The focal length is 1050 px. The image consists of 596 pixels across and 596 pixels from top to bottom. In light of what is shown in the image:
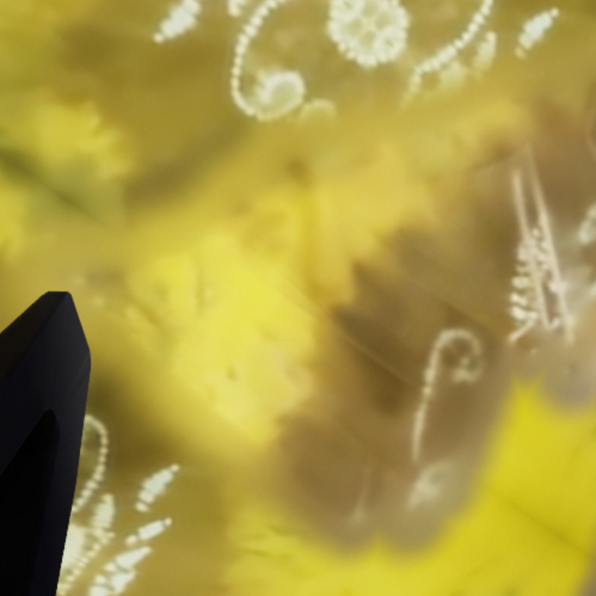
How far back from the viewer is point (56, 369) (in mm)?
132

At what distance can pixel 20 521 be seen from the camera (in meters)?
0.130

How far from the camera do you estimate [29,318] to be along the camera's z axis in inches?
5.09

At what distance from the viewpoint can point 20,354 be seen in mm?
121

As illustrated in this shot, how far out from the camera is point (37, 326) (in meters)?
0.127

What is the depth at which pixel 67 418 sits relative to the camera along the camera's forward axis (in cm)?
13.7

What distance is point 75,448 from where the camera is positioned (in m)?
0.140

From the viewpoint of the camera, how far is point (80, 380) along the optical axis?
142mm
